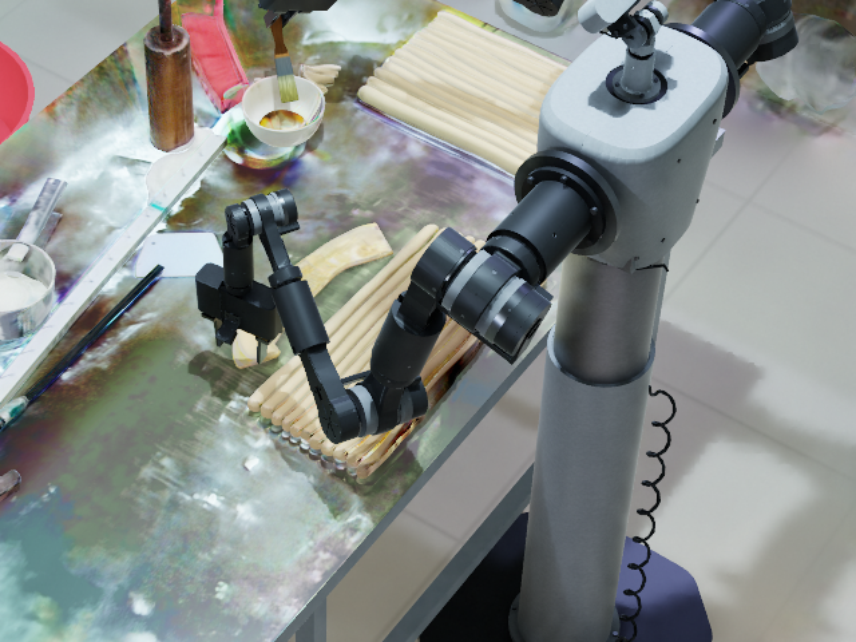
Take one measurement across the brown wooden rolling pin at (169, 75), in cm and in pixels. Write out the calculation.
Real size ≈ 7.9 cm
Edges: (146, 77), (191, 74)
Apparent size = sqrt((191 - 146)^2 + (77 - 74)^2) = 45 px
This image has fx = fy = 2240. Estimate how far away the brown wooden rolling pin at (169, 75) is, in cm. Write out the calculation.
Depth = focal length * real size / apparent size = 2240 * 7.9 / 45 = 393.2 cm
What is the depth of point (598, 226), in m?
3.220
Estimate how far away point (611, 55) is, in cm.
332.1
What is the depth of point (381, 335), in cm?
327.4
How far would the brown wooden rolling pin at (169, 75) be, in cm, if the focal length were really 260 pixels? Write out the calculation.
Depth = focal length * real size / apparent size = 260 * 7.9 / 45 = 45.6 cm
